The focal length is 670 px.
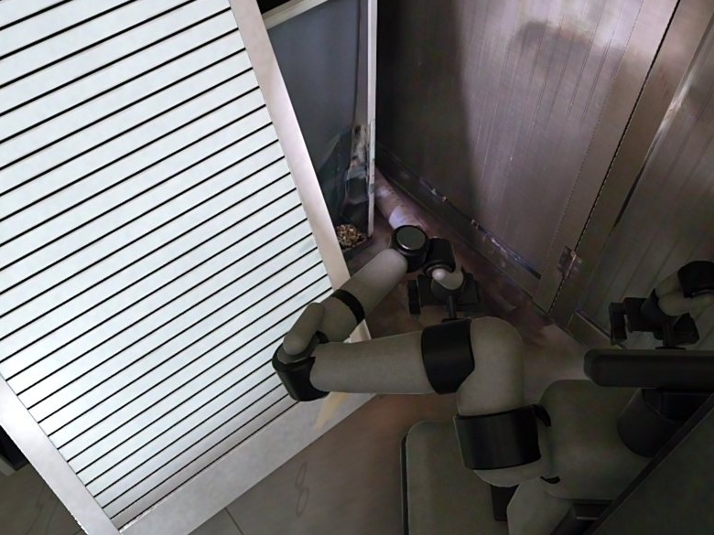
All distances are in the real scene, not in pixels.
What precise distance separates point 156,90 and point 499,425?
2.223 ft

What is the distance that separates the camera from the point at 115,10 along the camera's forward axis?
3.008ft

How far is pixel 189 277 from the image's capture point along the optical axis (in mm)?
1131

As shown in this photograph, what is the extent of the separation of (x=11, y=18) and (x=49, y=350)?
1.634 ft

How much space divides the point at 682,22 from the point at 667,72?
8.1cm

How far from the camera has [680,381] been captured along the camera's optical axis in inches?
26.85

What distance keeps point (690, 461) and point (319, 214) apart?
0.793 metres

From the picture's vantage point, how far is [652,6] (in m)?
0.996

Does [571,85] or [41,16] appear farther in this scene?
[571,85]

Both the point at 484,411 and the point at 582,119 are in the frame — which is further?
the point at 582,119

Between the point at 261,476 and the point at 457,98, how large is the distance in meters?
0.911

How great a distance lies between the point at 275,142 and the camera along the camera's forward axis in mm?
1141

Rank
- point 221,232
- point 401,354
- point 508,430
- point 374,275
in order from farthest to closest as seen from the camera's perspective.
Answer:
point 221,232 → point 374,275 → point 401,354 → point 508,430

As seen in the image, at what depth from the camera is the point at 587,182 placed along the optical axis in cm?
128.5

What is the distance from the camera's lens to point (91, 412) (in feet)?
3.639

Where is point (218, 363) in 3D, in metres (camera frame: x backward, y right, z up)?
(-1.227, -0.258, -0.177)

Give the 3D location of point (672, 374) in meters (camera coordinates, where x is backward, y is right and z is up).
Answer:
(-0.681, 0.303, -0.103)

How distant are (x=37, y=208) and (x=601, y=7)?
92.4cm

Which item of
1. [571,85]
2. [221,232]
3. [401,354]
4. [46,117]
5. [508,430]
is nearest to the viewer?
[508,430]

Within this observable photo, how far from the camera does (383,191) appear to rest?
70.28 inches

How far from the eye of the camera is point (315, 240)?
1261 millimetres

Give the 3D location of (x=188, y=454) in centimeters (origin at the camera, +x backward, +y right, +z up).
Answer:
(-125.8, -32.2, -35.5)

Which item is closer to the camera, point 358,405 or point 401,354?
point 401,354
